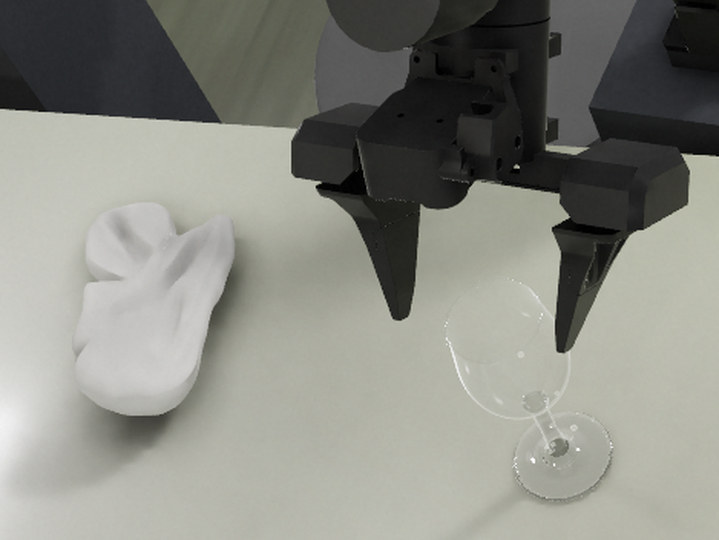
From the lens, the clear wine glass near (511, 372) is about 3 ft away.
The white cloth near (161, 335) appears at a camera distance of 4 ft.
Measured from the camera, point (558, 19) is 5 ft away.
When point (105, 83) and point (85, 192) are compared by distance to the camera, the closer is point (85, 192).
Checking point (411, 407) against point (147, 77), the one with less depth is point (411, 407).
